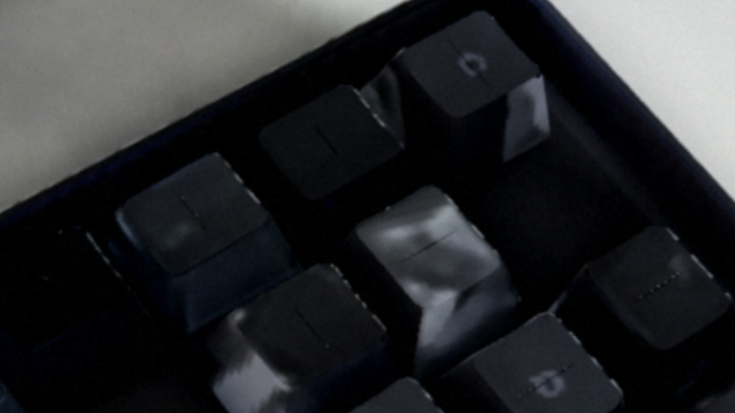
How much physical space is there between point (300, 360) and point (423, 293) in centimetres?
1.6

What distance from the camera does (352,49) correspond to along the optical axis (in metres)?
0.27

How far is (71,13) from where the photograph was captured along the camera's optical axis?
27.8 centimetres

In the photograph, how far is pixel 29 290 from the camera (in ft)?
0.79

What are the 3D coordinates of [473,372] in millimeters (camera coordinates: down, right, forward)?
(18, 12, 241)

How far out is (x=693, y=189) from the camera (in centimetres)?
26.2

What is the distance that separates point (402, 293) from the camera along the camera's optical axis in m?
0.25

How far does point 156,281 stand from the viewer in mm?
247

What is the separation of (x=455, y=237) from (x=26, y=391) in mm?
51

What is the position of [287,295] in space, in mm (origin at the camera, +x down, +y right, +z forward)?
(10, -9, 244)

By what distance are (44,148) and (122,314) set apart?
0.03 meters

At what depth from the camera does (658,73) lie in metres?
0.28

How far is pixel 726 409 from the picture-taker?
9.58 inches

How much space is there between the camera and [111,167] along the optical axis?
9.84 inches

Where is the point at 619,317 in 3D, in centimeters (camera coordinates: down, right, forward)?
(1.2, 2.8, 24.7)
